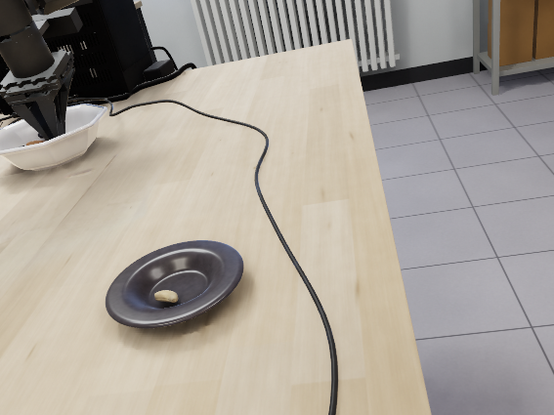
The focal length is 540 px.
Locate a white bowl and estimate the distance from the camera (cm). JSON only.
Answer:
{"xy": [88, 119], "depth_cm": 83.0}

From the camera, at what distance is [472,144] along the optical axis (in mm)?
2346

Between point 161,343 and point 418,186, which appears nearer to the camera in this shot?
point 161,343

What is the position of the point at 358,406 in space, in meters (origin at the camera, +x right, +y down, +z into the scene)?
(0.045, 0.111, 0.293)

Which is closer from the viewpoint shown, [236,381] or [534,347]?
[236,381]

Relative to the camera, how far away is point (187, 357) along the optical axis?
1.178 ft

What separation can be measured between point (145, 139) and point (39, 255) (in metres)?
0.302

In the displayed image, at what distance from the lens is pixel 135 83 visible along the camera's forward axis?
1067 mm

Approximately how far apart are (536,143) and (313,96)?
173.4cm

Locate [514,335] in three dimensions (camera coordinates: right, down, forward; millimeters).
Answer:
(591, 318, 1317)

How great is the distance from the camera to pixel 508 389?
117.7cm

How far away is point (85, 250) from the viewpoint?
53.0 centimetres

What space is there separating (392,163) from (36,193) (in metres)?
1.831

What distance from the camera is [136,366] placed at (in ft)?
1.187

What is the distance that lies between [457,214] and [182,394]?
5.540 feet

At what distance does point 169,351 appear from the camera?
1.211 feet

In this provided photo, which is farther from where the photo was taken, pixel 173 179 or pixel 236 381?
pixel 173 179

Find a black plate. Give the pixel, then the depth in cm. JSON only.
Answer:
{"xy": [197, 269], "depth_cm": 44.1}

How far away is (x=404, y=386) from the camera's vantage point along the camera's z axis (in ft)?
0.981
